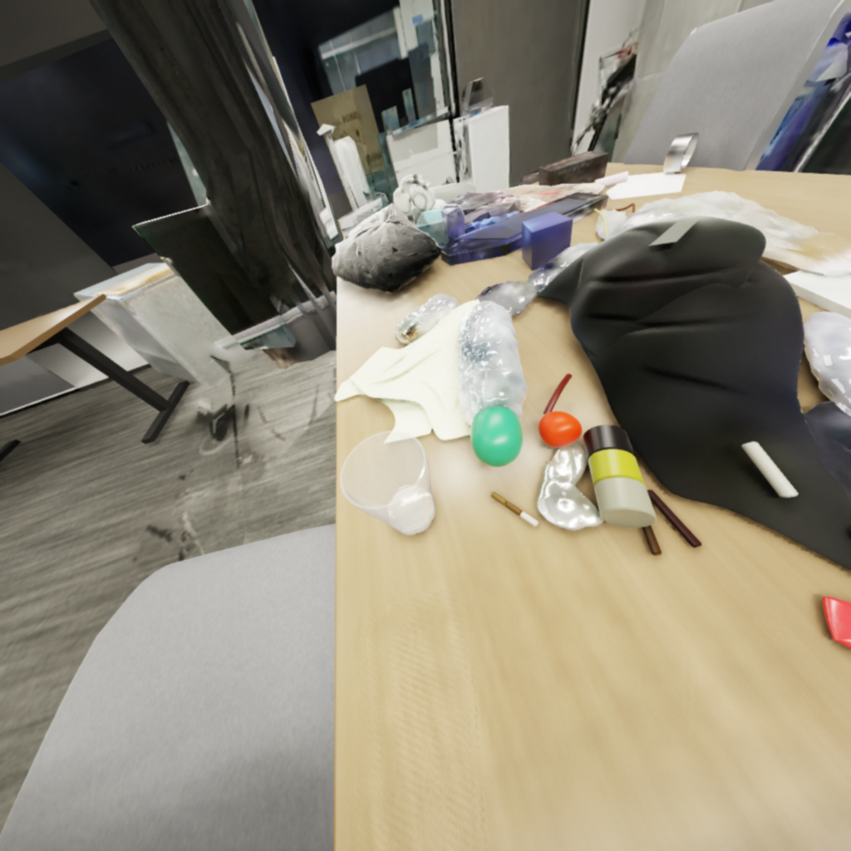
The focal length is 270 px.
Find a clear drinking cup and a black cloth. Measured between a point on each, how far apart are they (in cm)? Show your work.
Clear drinking cup: pixel (396, 489), depth ≈ 33.1 cm
Black cloth: pixel (702, 341), depth ≈ 30.5 cm
Difference across the image ≈ 39.5 cm
Depth difference = 33.1 − 30.5 = 2.6 cm
Total distance = √(difference across the image² + depth difference²) = √(39.5² + 2.6²) = 39.6 cm
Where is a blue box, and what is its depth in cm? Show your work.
Position in the image: (557, 233)
Opposite edges: (521, 241), (570, 241)
Apparent size = 570 − 521 = 49 px
True size ≈ 11.4 cm
Distance = focal length × true size / apparent size = 270 × 11.4 / 49 = 62.8 cm
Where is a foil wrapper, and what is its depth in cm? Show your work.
Position in the image: (560, 493)
Opposite edges: (554, 453), (574, 530)
Apparent size = √((574 − 554)² + (530 − 453)²) = 80 px
True size ≈ 9.1 cm
Distance = focal length × true size / apparent size = 270 × 9.1 / 80 = 30.7 cm
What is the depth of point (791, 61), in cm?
64.9
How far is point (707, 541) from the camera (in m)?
0.24
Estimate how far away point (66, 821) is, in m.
0.34
